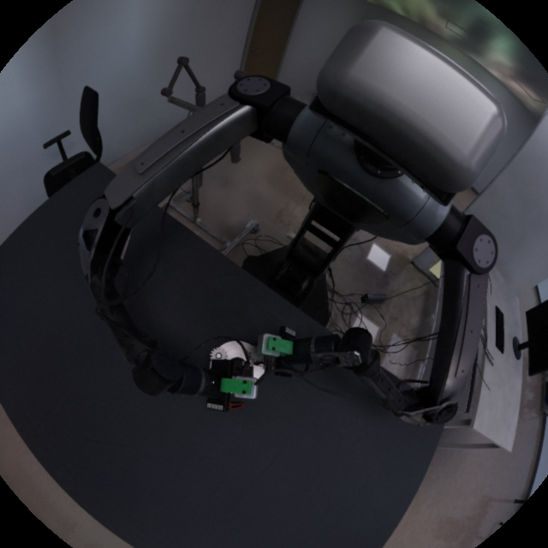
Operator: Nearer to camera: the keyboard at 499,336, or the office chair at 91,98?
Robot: Looks like the office chair.
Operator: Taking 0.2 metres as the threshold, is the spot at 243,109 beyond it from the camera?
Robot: yes
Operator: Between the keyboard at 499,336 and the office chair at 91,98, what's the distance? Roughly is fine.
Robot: Roughly 3.03 metres.
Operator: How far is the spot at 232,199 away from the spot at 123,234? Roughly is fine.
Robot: Roughly 1.76 metres in a straight line.
